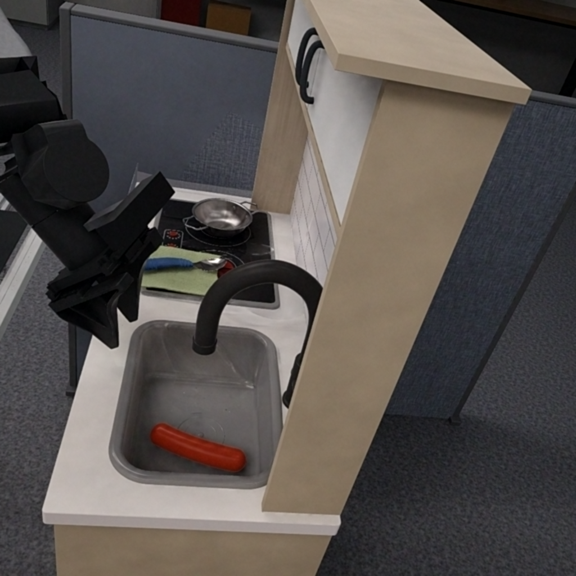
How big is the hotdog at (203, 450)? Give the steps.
Physical size ≈ 11.4 cm
Edge pixels: (150, 432), (245, 464)
Size in the image = √((245 - 150)² + (464 - 432)²) = 100 px
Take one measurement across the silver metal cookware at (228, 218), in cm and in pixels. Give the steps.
Physical size ≈ 9.6 cm
Edge pixels: (192, 214), (251, 221)
Size in the image = √((251 - 192)² + (221 - 214)²) = 59 px
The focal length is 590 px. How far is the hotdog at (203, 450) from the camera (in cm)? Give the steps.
Depth = focal length × physical size / size in the image = 590 × 11.4 / 100 = 67.3 cm
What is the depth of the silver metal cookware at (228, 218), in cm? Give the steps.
Depth = focal length × physical size / size in the image = 590 × 9.6 / 59 = 96.0 cm
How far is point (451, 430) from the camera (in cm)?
160.9
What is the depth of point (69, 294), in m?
0.581
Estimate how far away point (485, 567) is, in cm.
129.0
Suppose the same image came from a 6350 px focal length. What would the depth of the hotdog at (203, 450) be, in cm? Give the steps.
Depth = focal length × physical size / size in the image = 6350 × 11.4 / 100 = 723.9 cm
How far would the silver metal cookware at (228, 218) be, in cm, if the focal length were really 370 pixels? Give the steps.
Depth = focal length × physical size / size in the image = 370 × 9.6 / 59 = 60.2 cm
